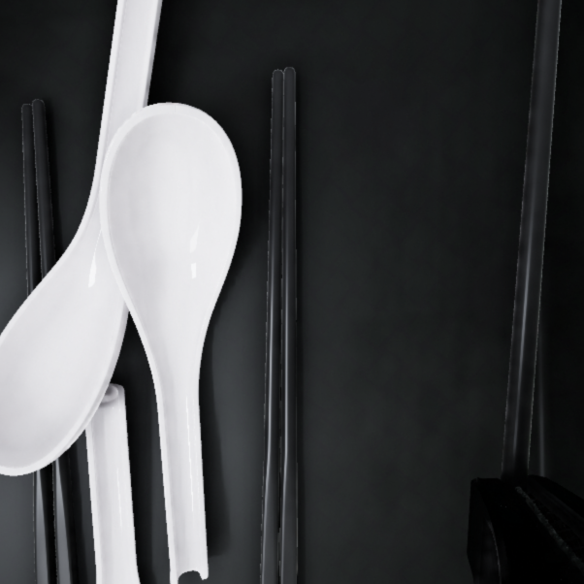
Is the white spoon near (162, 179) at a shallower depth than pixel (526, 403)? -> No
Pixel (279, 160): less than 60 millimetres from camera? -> No
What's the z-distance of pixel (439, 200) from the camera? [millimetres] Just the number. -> 156
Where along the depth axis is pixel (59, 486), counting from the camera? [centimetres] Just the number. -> 17.1
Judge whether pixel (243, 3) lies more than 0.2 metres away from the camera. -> No
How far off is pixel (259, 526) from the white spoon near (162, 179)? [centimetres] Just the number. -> 12.5
